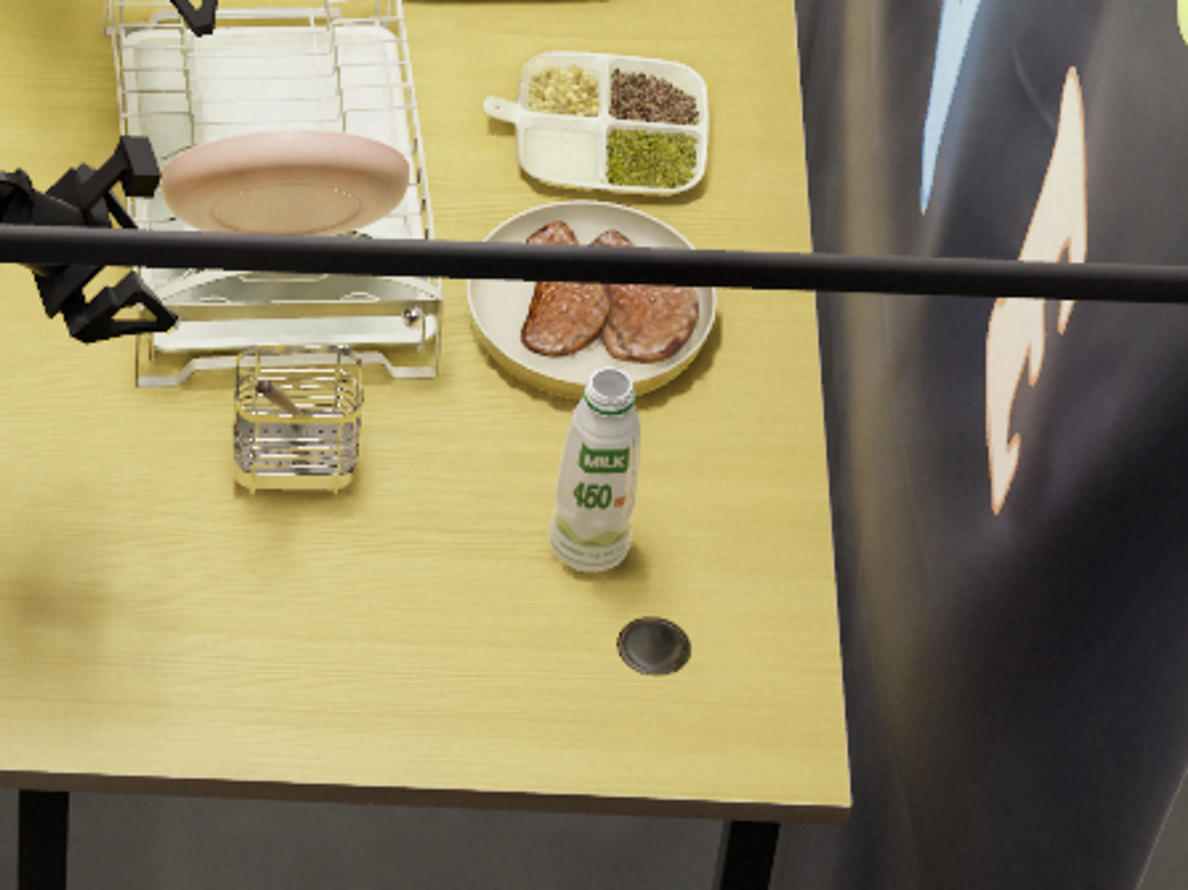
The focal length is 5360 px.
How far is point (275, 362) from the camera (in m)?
4.434
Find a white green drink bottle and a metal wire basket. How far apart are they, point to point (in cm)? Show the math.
White green drink bottle: pixel (591, 527), depth ~ 428.3 cm
Metal wire basket: pixel (261, 450), depth ~ 437.8 cm
Difference in the image plane ~ 27.2 cm
Depth difference = 437.8 - 428.3 = 9.5 cm
Total distance = sqrt(difference in the image plane**2 + depth difference**2) = sqrt(27.2**2 + 9.5**2) = 28.8 cm
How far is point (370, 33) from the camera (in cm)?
471.3
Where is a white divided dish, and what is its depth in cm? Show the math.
Position in the image: (570, 144)
Edges: (489, 115), (706, 129)
Span in the image = sqrt((706 - 489)**2 + (129 - 115)**2) = 217 px
True span ~ 19.0 cm
Distance from the camera = focal length * true span / span in the image = 5360 * 19.0 / 217 = 469.3 cm
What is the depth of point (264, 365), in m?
4.431
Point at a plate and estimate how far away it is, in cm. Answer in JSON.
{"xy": [503, 330], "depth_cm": 450.1}
